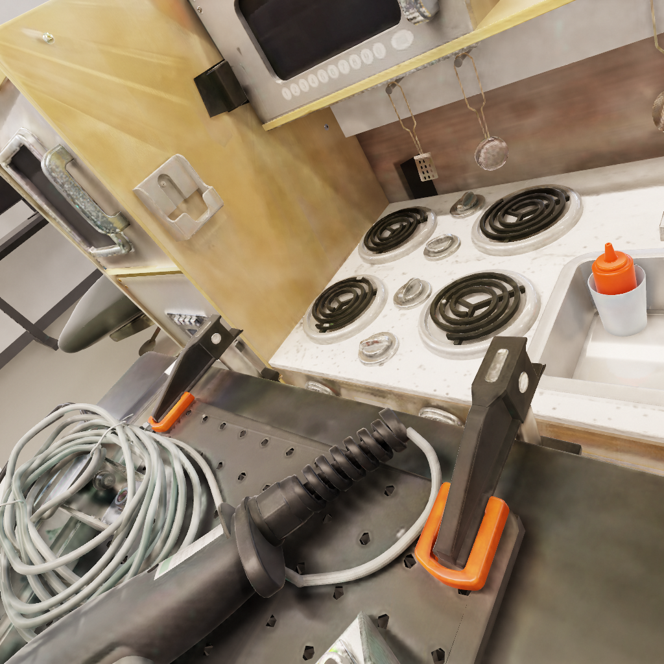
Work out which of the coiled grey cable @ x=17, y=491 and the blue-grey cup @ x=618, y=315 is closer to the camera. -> The coiled grey cable.
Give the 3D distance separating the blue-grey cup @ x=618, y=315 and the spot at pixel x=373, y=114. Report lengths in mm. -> 442 mm.
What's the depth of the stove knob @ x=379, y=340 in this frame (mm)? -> 532 mm.
